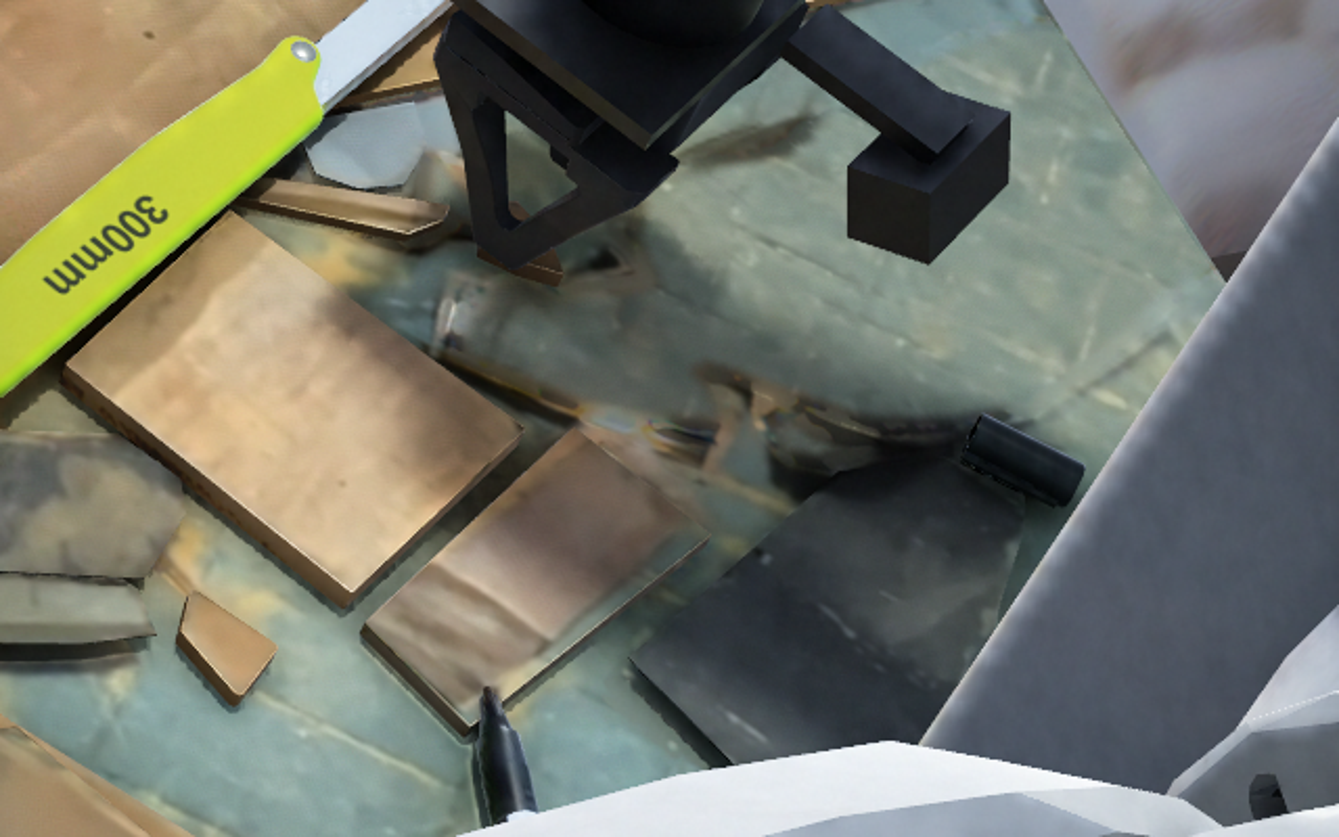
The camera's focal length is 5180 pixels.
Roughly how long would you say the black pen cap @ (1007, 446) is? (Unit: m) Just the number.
0.03
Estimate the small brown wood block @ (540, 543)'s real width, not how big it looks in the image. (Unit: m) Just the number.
0.04
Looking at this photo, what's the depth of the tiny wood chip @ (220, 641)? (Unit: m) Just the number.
1.29
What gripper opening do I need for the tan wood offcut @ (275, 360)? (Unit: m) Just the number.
0.10
